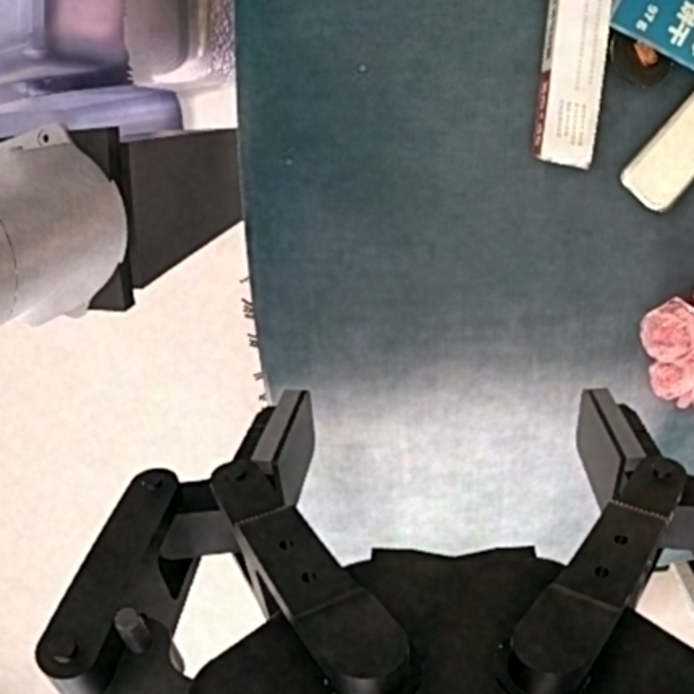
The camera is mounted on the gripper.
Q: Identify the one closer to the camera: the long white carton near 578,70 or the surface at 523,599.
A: the surface at 523,599
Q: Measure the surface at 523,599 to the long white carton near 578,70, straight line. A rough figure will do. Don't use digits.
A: thirty-eight centimetres
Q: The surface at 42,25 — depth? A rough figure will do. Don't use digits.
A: thirty-nine centimetres
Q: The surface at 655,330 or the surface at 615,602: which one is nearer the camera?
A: the surface at 615,602
